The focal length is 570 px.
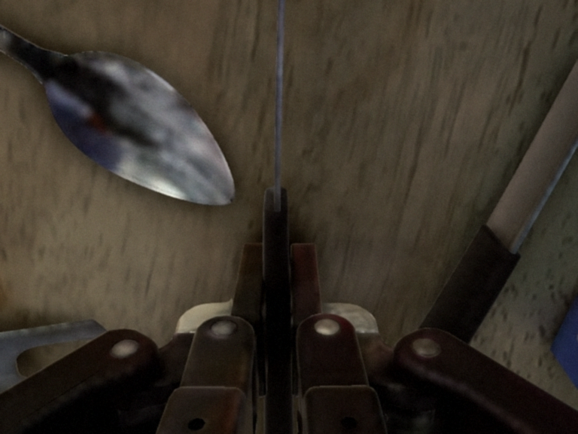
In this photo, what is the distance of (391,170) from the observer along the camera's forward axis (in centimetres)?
15.0

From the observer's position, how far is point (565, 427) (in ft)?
0.294

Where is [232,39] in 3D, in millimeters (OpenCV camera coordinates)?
(-13, -42, 137)

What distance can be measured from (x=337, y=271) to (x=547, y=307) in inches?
2.48

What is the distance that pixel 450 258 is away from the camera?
16.1cm

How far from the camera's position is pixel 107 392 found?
10.1 centimetres

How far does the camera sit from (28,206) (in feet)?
0.507

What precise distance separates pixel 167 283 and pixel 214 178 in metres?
0.040

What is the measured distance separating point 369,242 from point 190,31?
0.072m

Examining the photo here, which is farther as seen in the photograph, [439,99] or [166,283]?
[166,283]

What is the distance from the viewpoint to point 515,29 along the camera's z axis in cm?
13.6

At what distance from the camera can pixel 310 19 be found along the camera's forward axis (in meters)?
0.135

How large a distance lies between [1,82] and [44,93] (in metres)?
0.010

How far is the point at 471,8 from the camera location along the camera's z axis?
13.4 centimetres

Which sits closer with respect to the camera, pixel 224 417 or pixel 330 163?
pixel 224 417

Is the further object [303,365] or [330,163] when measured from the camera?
[330,163]

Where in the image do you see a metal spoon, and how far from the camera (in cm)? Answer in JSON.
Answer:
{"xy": [138, 131], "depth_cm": 14.4}

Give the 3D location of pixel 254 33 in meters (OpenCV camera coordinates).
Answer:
(-0.008, -0.044, 0.136)
